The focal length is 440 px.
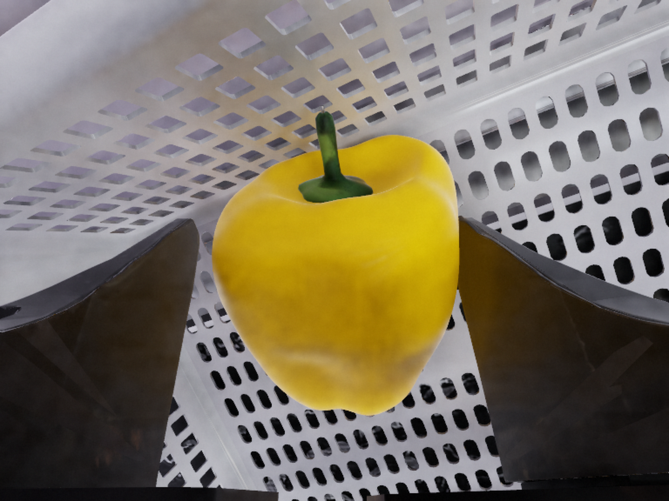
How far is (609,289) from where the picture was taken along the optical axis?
0.09 meters

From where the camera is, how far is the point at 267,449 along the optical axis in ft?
0.75

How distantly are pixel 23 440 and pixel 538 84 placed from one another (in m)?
0.17

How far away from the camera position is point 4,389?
0.06m

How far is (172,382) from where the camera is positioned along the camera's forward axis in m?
0.13

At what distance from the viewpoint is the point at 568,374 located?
88mm

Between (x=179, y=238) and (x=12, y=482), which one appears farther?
(x=179, y=238)

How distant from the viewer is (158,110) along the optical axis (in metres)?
0.10

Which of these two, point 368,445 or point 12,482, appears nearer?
point 12,482

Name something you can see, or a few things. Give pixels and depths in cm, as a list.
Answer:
- yellow bell pepper (324, 328): 11.1 cm
- white plastic basket (82, 44): 7.4 cm

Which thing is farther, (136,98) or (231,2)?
(136,98)

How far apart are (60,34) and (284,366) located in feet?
0.32

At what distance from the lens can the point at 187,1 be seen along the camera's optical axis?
69 millimetres

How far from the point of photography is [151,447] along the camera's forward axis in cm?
11.4

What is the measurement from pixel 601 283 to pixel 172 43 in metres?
0.10

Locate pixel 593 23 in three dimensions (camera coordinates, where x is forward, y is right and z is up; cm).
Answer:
(12.7, 7.5, 6.6)

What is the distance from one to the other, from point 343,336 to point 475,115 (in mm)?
95

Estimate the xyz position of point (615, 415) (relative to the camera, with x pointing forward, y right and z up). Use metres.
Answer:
(0.074, 0.048, -0.028)
